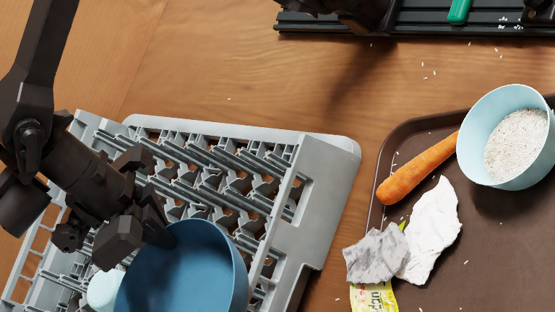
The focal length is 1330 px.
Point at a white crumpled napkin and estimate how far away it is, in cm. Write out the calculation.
Location: (441, 229)
Edges: (409, 282), (450, 185)
Span in the image = sqrt((450 - 409)^2 + (282 - 185)^2) = 105 px
True span: about 12.0 cm
Distance = focal length * true span / span in the image = 1330 * 12.0 / 105 = 152.0 cm
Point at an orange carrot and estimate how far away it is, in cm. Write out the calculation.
Location: (400, 183)
Edges: (413, 158), (428, 174)
Span in the image = sqrt((428 - 413)^2 + (174 - 158)^2) = 22 px
True span: about 2.6 cm
Distance = focal length * true span / span in the image = 1330 * 2.6 / 22 = 157.2 cm
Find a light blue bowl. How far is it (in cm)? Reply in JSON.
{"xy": [481, 126], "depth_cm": 149.1}
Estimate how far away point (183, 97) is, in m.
1.95
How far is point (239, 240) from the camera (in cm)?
159.8
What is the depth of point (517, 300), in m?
1.40
